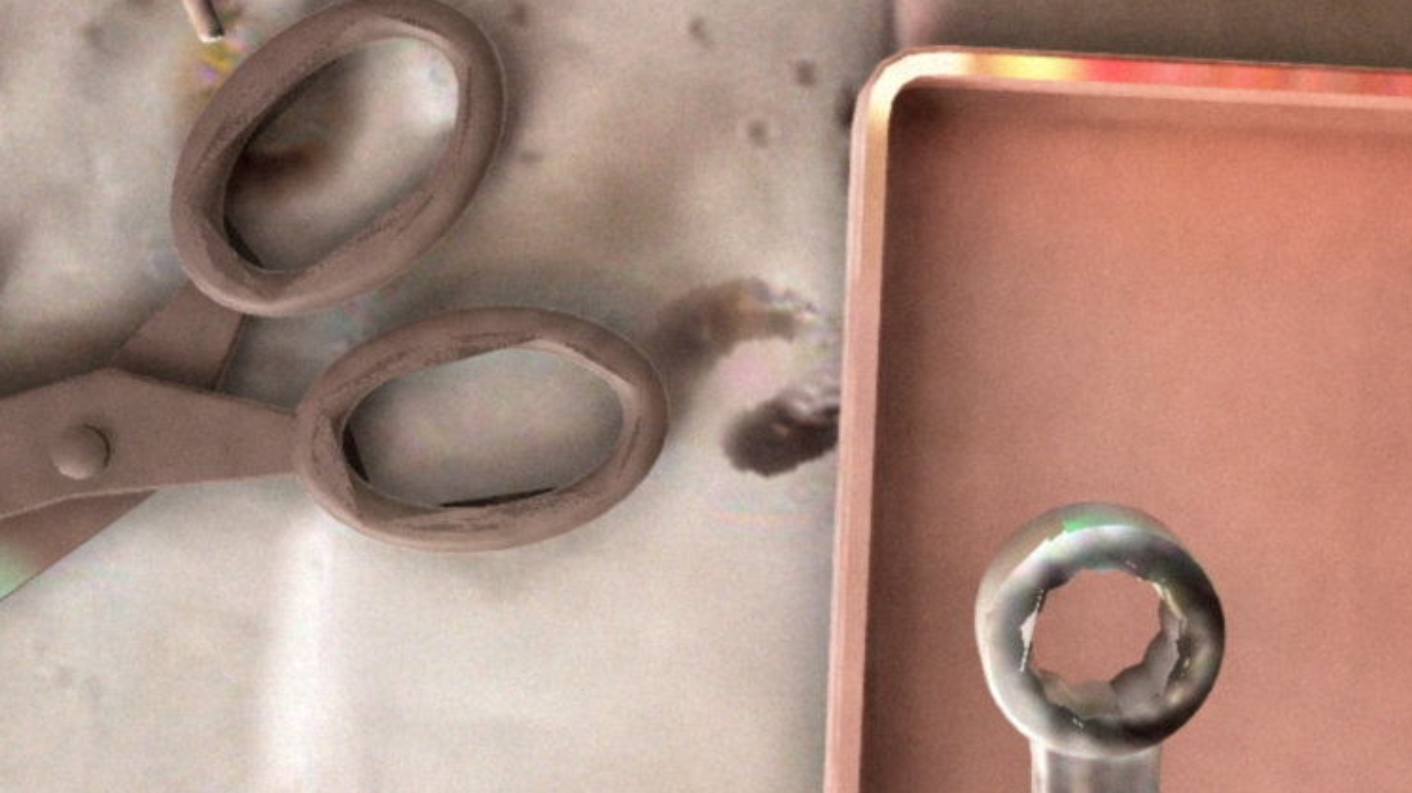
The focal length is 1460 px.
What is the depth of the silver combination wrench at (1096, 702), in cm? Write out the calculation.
True size ≈ 1.5 cm
Opposite edges: (997, 702), (1203, 702)
Size in the image = 1203 − 997 = 206 px
Distance = focal length × true size / size in the image = 1460 × 1.5 / 206 = 10.6 cm
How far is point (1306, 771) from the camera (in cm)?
17.7
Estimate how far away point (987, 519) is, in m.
0.17
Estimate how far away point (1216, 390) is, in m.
0.17
